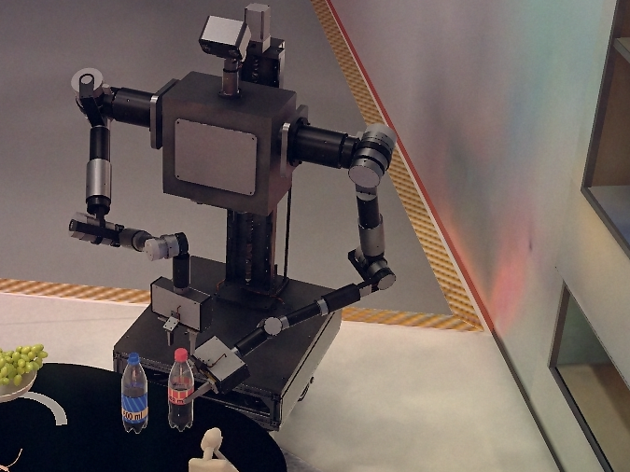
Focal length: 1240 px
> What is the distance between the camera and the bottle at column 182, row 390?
Roughly 3.08 m.
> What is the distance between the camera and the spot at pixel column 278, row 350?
Roughly 3.49 m.
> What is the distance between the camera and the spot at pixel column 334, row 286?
Roughly 4.49 m.
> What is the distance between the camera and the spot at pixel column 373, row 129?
Roughly 3.13 m.
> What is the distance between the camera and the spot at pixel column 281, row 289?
Roughly 3.73 m.
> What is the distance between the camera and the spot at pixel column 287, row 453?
Roughly 3.68 m.
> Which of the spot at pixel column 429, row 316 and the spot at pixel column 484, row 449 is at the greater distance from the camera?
The spot at pixel column 429, row 316 is deeper.
